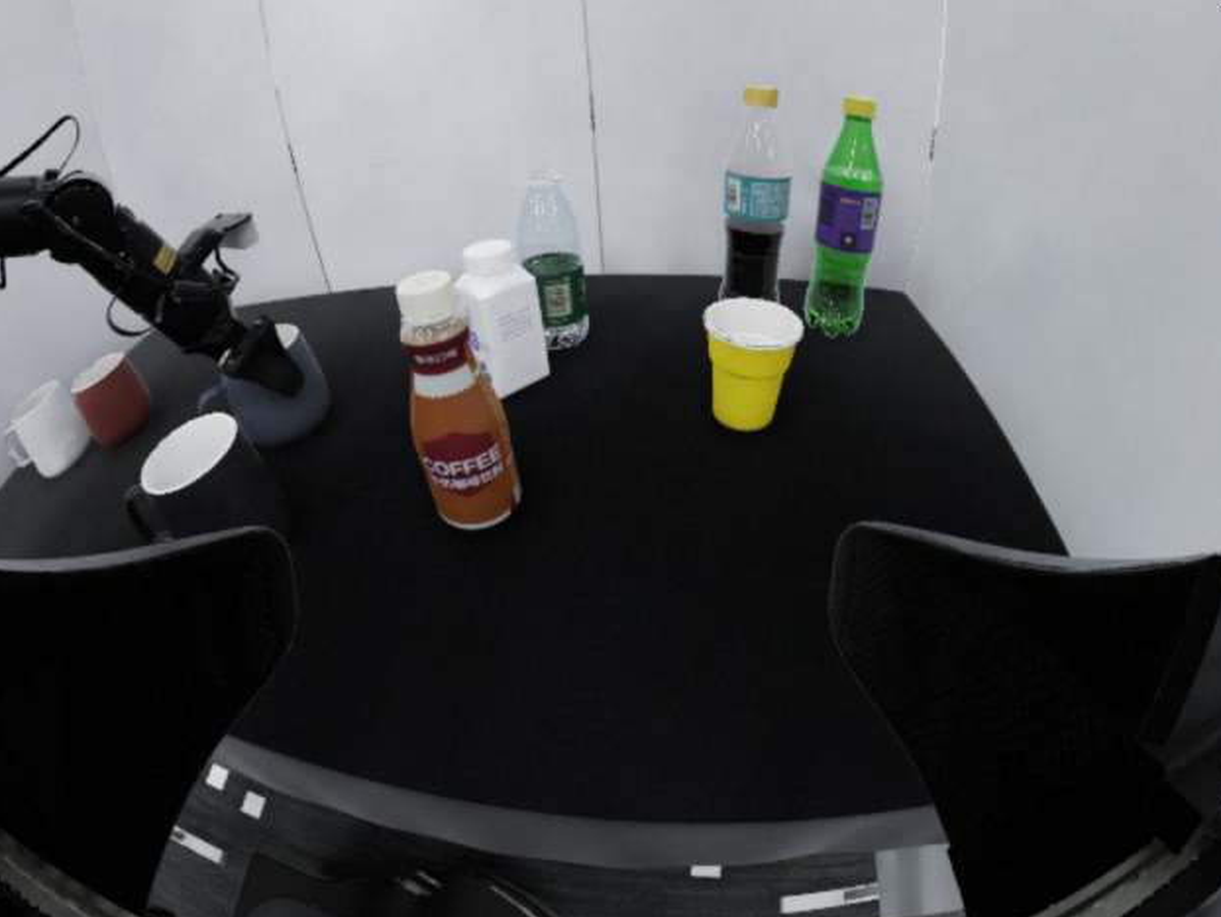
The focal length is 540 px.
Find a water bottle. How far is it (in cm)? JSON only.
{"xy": [546, 218], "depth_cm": 43.1}
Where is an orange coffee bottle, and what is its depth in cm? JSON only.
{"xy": [454, 389], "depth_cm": 28.3}
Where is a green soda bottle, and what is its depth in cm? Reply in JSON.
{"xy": [858, 220], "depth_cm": 42.0}
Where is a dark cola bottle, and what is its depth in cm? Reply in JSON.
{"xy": [758, 244], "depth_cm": 45.4}
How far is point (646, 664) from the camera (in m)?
0.28
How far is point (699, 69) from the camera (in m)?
0.47
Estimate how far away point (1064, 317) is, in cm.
31.0
